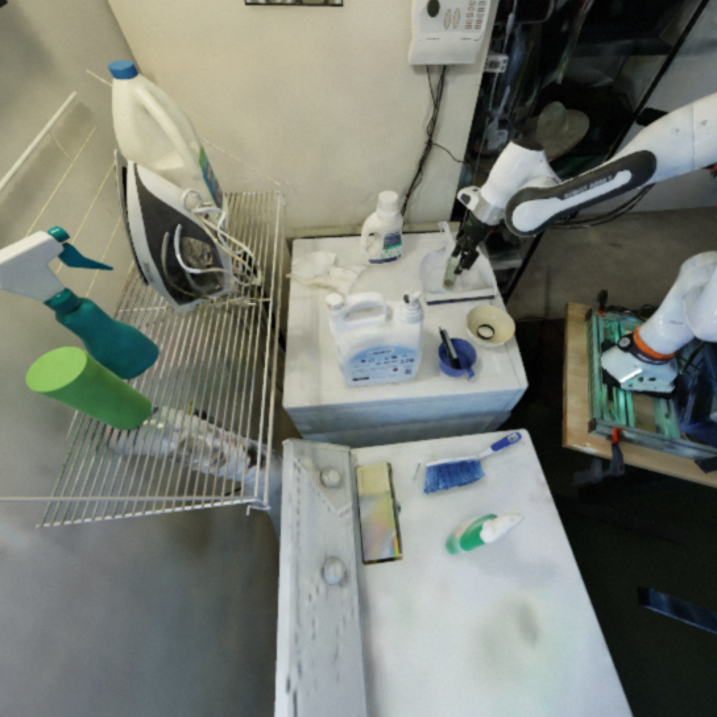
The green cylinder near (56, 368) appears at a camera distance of 17 inches.
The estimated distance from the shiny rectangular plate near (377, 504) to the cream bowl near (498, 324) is 25 inches.
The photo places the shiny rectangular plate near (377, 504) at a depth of 30 inches.
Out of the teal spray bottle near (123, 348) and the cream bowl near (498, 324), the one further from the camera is the cream bowl.
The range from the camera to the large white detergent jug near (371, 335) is 29 inches.
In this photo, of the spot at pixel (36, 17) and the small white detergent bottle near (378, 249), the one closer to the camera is the spot at pixel (36, 17).
